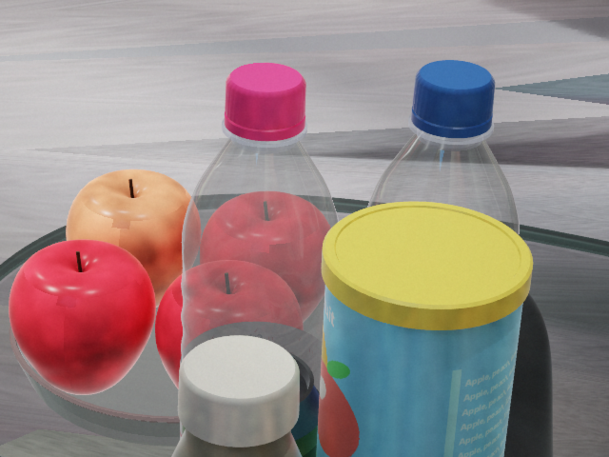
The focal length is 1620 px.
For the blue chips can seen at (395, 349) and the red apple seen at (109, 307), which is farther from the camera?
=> My answer is the red apple.
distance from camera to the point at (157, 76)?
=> 2055 millimetres, roughly.
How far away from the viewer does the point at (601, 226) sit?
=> The camera is 1756 millimetres from the point at (601, 226).
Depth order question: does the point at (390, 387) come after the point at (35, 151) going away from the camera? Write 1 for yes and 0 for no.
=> 0
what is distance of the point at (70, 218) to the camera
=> I'd say 840 millimetres.
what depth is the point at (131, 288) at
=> Roughly 768 millimetres from the viewpoint.
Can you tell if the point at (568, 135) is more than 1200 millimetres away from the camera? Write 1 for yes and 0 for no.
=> 1
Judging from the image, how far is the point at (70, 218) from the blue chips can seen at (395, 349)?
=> It comes to 351 millimetres.
